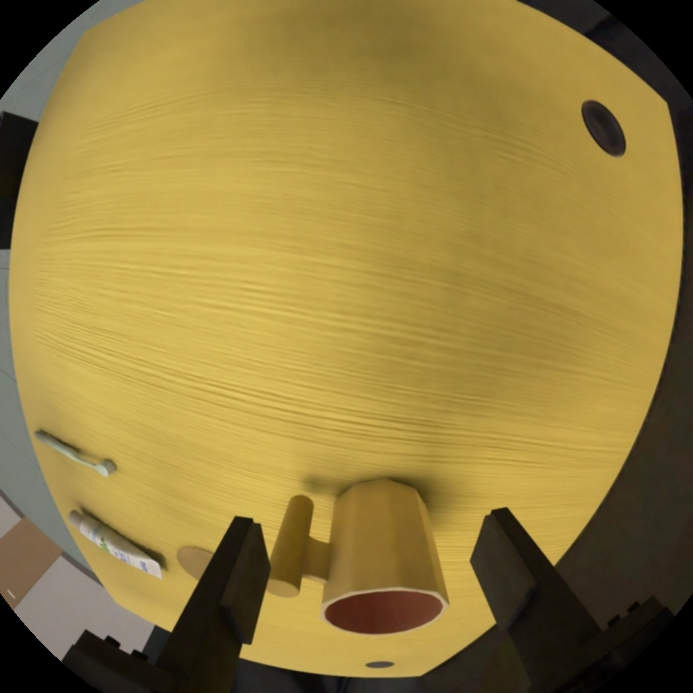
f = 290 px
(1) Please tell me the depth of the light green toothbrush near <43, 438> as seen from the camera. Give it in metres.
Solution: roughly 0.23 m
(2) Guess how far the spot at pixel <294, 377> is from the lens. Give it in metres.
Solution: roughly 0.20 m
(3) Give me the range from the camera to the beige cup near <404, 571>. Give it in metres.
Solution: roughly 0.13 m
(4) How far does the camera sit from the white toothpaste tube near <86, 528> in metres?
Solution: roughly 0.24 m
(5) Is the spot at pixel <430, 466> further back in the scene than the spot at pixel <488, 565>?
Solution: yes
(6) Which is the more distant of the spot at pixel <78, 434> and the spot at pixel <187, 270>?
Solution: the spot at pixel <78, 434>
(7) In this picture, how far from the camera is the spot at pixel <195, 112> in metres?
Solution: roughly 0.15 m
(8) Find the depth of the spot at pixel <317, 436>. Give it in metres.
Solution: roughly 0.21 m
